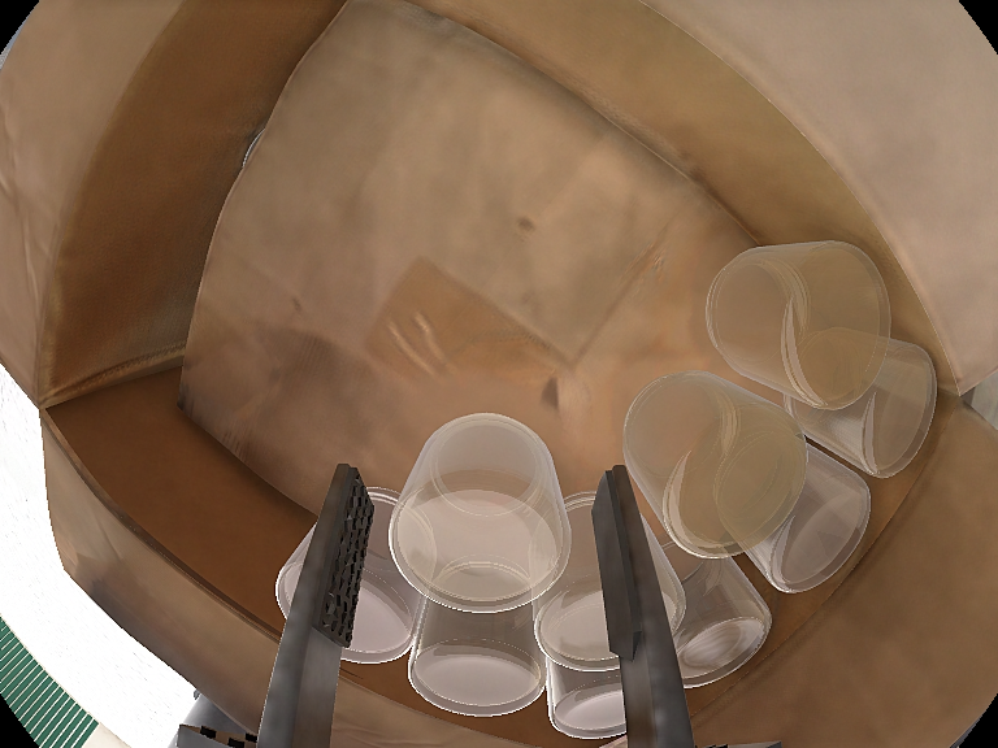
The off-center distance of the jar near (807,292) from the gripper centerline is 10.1 centimetres right.
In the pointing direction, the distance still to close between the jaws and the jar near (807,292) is 2.3 centimetres.
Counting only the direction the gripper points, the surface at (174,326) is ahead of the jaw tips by 10.6 centimetres.
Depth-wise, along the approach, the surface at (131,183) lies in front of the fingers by 6.6 centimetres.
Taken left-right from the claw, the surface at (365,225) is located 5.1 centimetres left.
